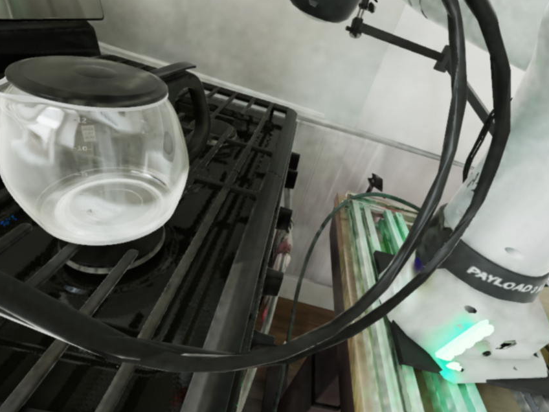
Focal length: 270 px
> Find the depth of the spot at pixel (89,375). Answer in centimetres.
22.3 centimeters
> How much farther than the spot at pixel (207,305) is the stove grate near (276,168) from the camera? Answer in centimetres.
18.6 centimeters
> How far into the scene is the glass coffee carafe near (40,164), counting from the camera? Answer in centimetres.
20.7 centimeters
> Which is farther away in this picture, the spot at pixel (495,328) or the spot at pixel (300,87)?
the spot at pixel (300,87)
> what depth is the spot at pixel (215,386) at
Answer in centimetres.
20.6 centimeters
